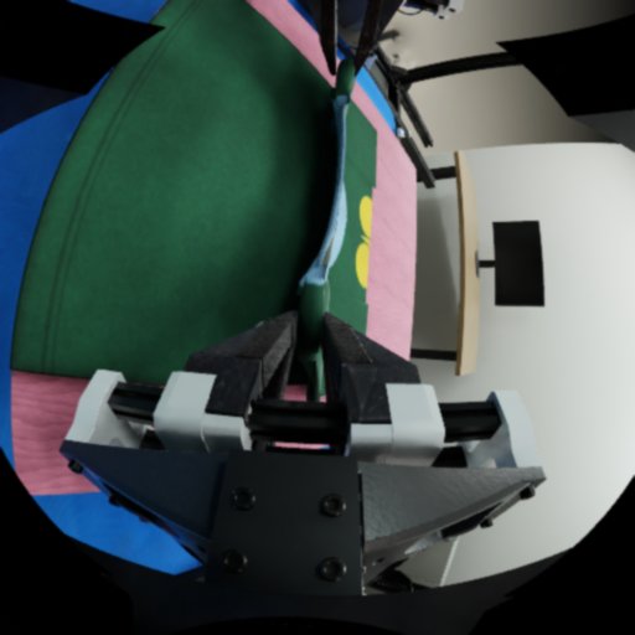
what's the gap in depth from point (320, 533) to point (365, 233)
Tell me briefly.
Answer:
Compared with point (320, 533), point (365, 233) is farther from the lens by 25 cm.
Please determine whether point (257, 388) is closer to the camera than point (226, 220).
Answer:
Yes.
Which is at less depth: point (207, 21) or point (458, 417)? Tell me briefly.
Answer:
Comparing point (207, 21) with point (458, 417), the nearer to the camera is point (458, 417).
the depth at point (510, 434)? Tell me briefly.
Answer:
From the lens, point (510, 434) is about 8 cm away.
